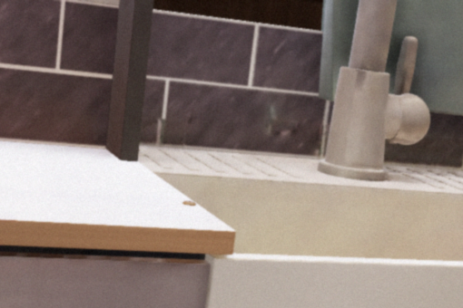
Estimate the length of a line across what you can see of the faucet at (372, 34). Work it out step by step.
Real size ≈ 2.5 cm
Endpoints: (354, 31), (390, 37)
Size in pixels = √((390 − 354)² + (37 − 31)²) = 36 px
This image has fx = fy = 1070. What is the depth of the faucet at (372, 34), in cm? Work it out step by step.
Distance from the camera = focal length × real size ÷ size in pixels = 1070 × 2.5 ÷ 36 = 74.3 cm
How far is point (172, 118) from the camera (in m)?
0.774
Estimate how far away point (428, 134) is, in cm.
85.1
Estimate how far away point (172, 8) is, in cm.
89.8
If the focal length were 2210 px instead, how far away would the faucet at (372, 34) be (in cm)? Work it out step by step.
Distance from the camera = focal length × real size ÷ size in pixels = 2210 × 2.5 ÷ 36 = 153.5 cm
